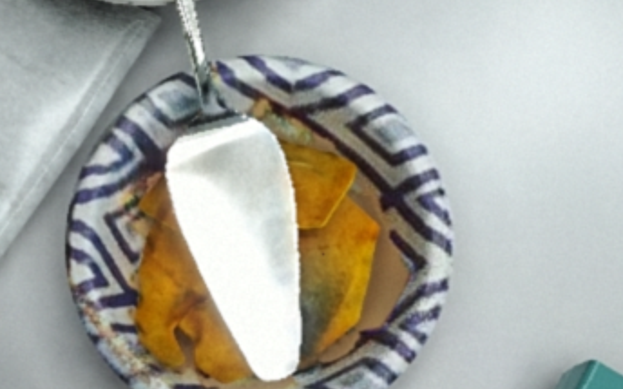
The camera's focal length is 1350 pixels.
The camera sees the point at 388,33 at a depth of 0.586 m.
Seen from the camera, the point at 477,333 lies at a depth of 0.556 m.
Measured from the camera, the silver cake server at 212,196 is 0.535 m away.
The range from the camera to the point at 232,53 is 0.582 m.
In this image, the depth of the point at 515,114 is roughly 0.579 m.
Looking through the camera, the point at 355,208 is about 0.555 m away.
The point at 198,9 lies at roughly 0.587 m from the camera.
